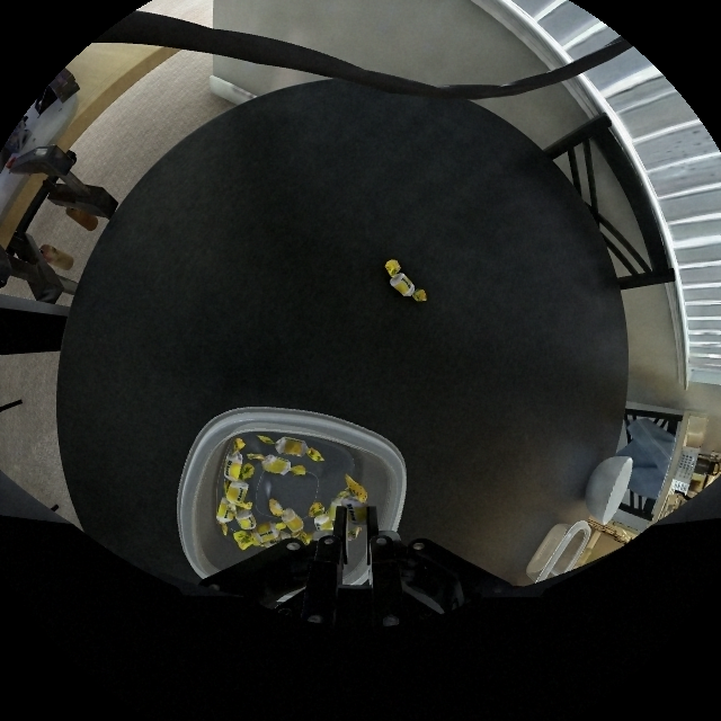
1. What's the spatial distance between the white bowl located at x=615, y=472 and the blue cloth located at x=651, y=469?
30.8 inches or so.
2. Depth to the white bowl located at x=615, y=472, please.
Estimated at 15.4 inches.
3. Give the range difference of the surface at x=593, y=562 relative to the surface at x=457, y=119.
Roughly -10.7 inches.
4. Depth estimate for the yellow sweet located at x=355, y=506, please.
The camera is 6.5 inches from the yellow sweet located at x=355, y=506.
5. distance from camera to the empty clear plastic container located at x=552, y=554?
Depth: 14.6 inches.
